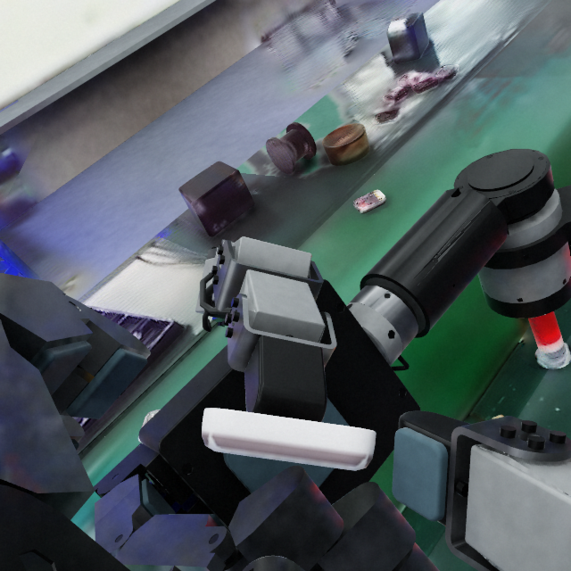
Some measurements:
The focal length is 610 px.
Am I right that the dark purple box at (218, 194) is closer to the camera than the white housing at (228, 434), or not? No
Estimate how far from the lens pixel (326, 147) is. Roughly 47.6 inches from the viewpoint.
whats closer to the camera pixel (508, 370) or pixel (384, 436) The closer one is pixel (384, 436).
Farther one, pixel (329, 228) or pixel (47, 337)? Pixel (329, 228) is further away.
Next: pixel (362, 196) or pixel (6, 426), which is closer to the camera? Pretty sure it's pixel (6, 426).
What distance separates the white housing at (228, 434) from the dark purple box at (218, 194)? approx 40.3 inches
